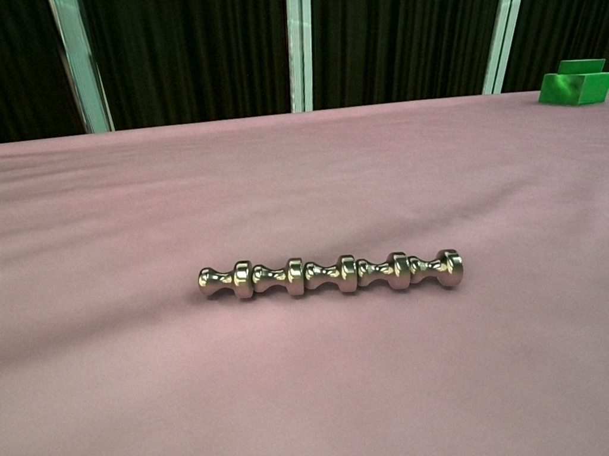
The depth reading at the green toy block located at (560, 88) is 450 mm.
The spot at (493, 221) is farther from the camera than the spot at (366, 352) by 62 mm.
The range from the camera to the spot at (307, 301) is 102 mm.
